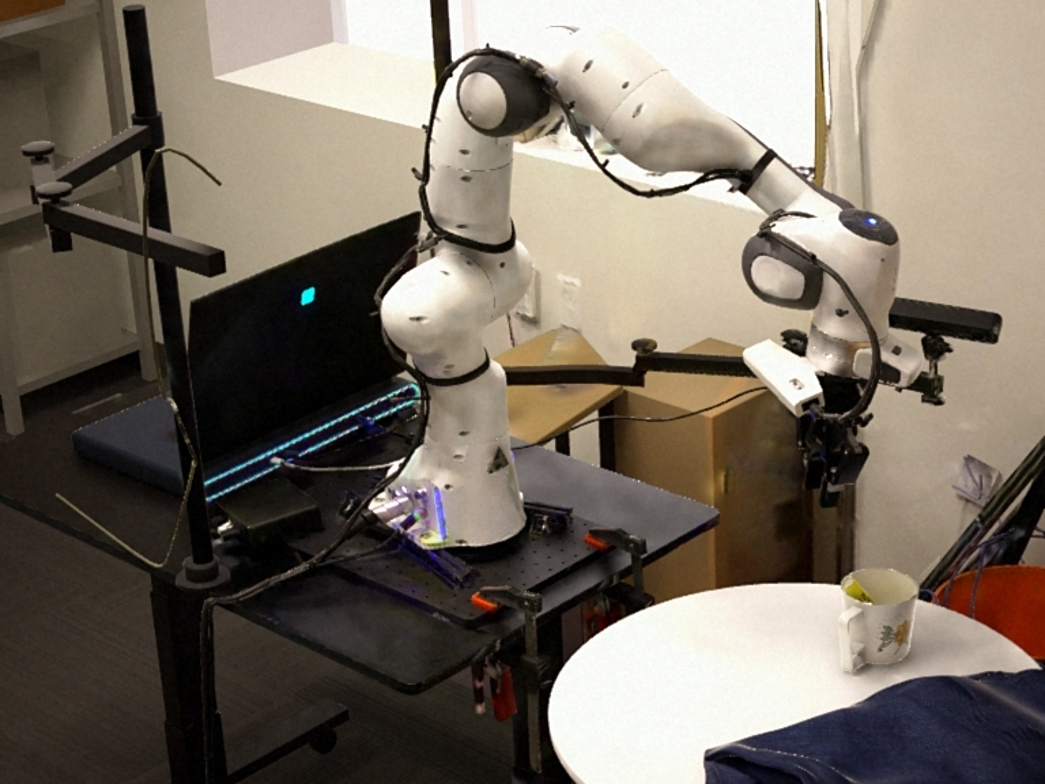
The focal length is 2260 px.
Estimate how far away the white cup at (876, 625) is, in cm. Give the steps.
Actual span: about 12.2 cm
Edges: (873, 664), (881, 568)
Span in pixels = sqrt((881 - 873)^2 + (664 - 568)^2) = 96 px
Depth = focal length * actual span / span in pixels = 2260 * 12.2 / 96 = 287.2 cm
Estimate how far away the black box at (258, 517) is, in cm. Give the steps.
Actual span: about 13.7 cm
Edges: (217, 531), (312, 499)
Span in pixels = sqrt((312 - 217)^2 + (531 - 499)^2) = 100 px
Depth = focal length * actual span / span in pixels = 2260 * 13.7 / 100 = 309.6 cm
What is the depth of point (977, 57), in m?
3.635
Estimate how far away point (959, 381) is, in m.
3.872
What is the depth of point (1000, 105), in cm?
363.4
